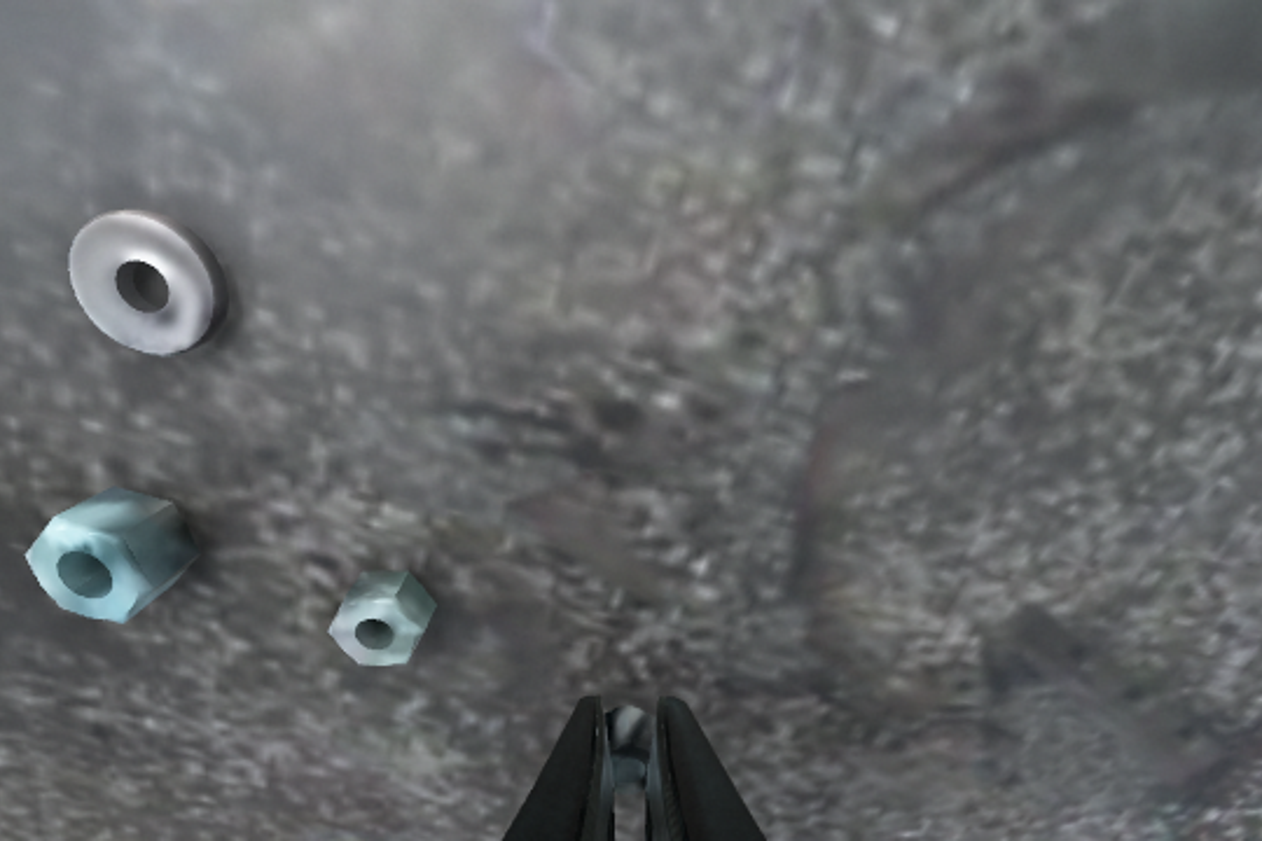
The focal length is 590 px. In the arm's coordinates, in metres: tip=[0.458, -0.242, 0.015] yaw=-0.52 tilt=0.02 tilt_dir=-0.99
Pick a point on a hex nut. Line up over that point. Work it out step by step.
Hex nut: pixel (94, 575)
Where the gripper would land: (623, 664)
Gap right in the image ≈ -0.080 m
Gap up in the image ≈ 0.025 m
Image right, in the arm's axes = (cos(yaw), sin(yaw)) = (cos(-0.52), sin(-0.52)) = (0.868, -0.497)
Image up, in the arm's axes = (-sin(yaw), cos(yaw)) = (0.497, 0.868)
Move = gap right × image right + gap up × image up = -0.080 × (0.868, -0.497) + 0.025 × (0.497, 0.868) = (-0.057, 0.061) m
New position = tip + move = (0.458, -0.242) + (-0.057, 0.061) = (0.401, -0.181) m
Length of the move = √((-0.057)² + 0.061²) = 0.083 m
Lined up before moving (within 0.02 m)? 0.083 ≥ 0.02, so no
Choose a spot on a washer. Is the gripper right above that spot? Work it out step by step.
Washer: pixel (96, 255)
Where the gripper would land: (623, 664)
Gap right in the image ≈ -0.068 m
Gap up in the image ≈ 0.071 m
Image right, in the arm's axes = (cos(yaw), sin(yaw)) = (cos(-0.52), sin(-0.52)) = (0.868, -0.497)
Image up, in the arm's axes = (-sin(yaw), cos(yaw)) = (0.497, 0.868)
Move = gap right × image right + gap up × image up = -0.068 × (0.868, -0.497) + 0.071 × (0.497, 0.868) = (-0.024, 0.095) m
New position = tip + move = (0.458, -0.242) + (-0.024, 0.095) = (0.434, -0.147) m
Length of the move = √((-0.024)² + 0.095²) = 0.098 m
Lined up (within 0.02 m)? 0.098 ≥ 0.02, so no
